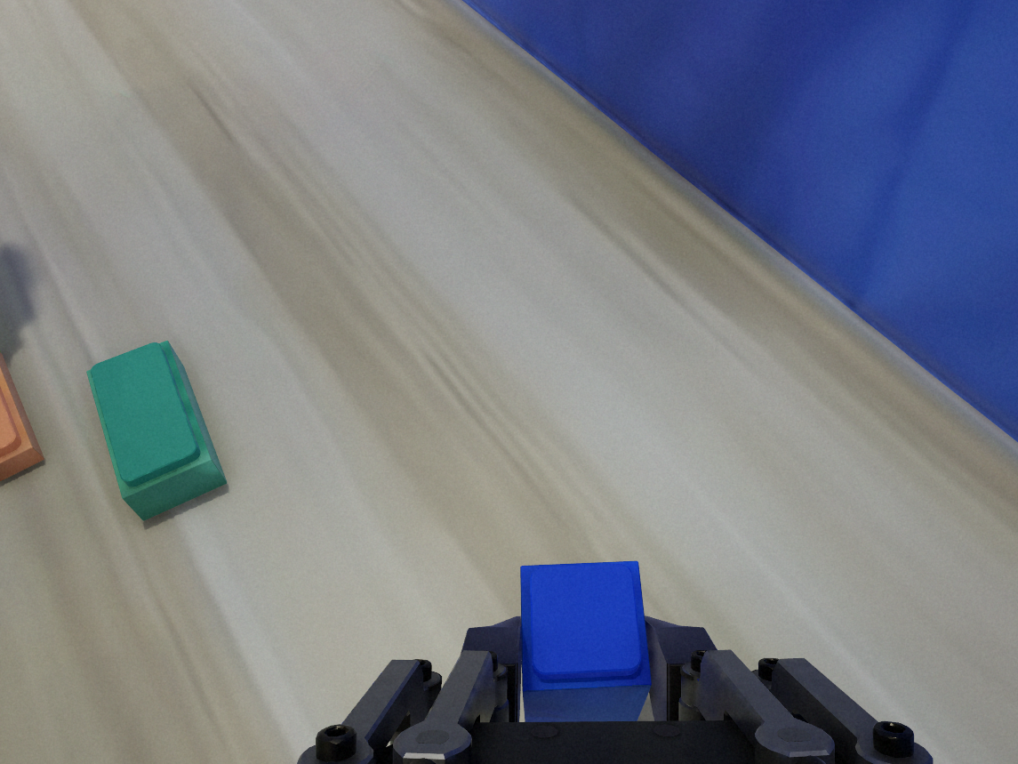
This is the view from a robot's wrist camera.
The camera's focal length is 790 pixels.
What distance separates the dark green flat brick near (155, 449) from the camera (cm)? Answer in a sentence.
Its depth is about 28.7 cm.

How long is the dark green flat brick near (155, 449) physically (cm)? Tell me briefly.
Looks like 6.5 cm.

